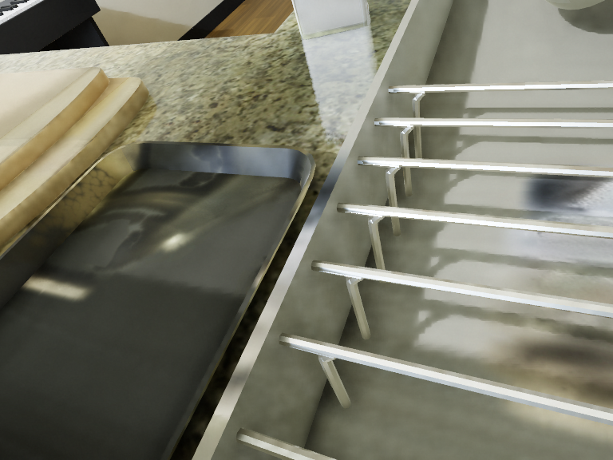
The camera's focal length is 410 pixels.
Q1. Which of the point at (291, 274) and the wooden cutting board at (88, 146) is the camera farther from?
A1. the wooden cutting board at (88, 146)

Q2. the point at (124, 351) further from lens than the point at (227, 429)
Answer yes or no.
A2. yes

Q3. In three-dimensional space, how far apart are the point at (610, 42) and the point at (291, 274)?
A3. 11.9 inches

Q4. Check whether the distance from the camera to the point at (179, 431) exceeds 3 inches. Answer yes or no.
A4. yes

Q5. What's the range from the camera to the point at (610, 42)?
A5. 11.0 inches

